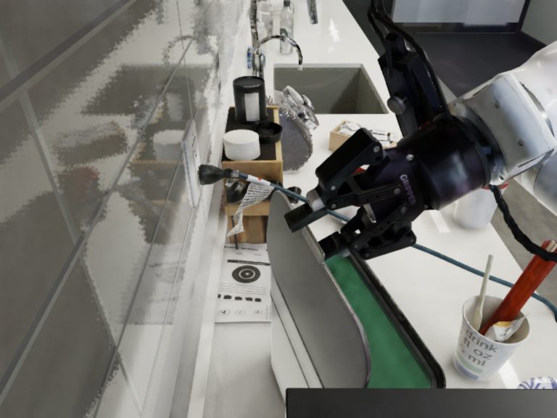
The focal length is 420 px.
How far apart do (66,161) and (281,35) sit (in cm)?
120.5

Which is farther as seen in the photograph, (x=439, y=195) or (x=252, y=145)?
(x=252, y=145)

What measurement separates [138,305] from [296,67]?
1639 mm

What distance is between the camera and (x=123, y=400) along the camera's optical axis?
1.127 ft

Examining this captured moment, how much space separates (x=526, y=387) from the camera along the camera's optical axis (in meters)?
0.596

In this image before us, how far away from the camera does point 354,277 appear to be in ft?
1.872

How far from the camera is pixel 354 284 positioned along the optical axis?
0.574 m

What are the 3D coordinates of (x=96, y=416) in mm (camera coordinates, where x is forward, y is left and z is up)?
(290, 125, -142)

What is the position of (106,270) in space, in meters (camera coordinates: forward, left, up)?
(0.311, 0.126, -0.045)

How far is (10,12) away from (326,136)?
1127mm

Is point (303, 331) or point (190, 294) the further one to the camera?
point (190, 294)

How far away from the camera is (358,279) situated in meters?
0.557

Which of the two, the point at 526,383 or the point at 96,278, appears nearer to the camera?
the point at 96,278

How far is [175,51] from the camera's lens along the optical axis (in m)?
0.536

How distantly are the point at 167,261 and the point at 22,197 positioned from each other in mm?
294

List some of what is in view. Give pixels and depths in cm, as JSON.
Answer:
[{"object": "white small container", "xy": [246, 149], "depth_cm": 76.5}, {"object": "black container", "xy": [252, 99], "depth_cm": 87.2}, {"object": "paper cup", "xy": [483, 351], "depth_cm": 58.8}, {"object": "crumpled white wrapper", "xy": [509, 328], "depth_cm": 57.5}, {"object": "power cord", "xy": [260, 186], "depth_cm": 66.7}]

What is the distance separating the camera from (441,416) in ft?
0.877

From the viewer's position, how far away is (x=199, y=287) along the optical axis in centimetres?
65.6
